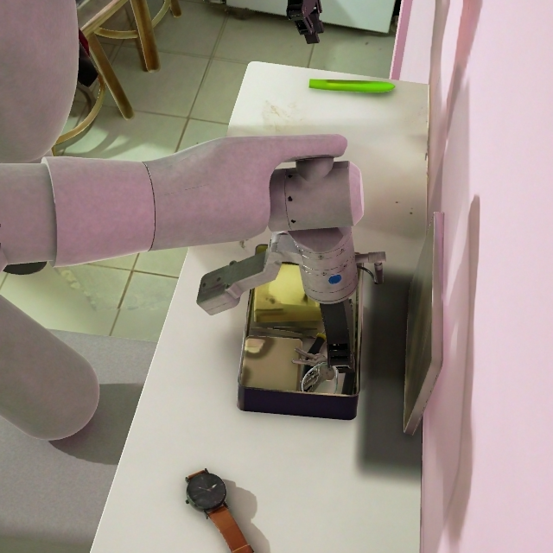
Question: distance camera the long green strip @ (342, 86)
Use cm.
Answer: The long green strip @ (342, 86) sits about 145.9cm away.

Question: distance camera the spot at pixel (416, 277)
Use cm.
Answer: The spot at pixel (416, 277) sits about 113.8cm away.

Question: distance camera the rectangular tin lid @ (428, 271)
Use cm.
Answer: The rectangular tin lid @ (428, 271) sits about 105.2cm away.

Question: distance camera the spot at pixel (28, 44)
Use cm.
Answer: The spot at pixel (28, 44) sits about 105.3cm away.

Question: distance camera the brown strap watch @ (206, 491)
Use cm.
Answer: The brown strap watch @ (206, 491) sits about 96.1cm away.

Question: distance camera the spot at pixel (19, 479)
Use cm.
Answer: The spot at pixel (19, 479) sits about 171.3cm away.

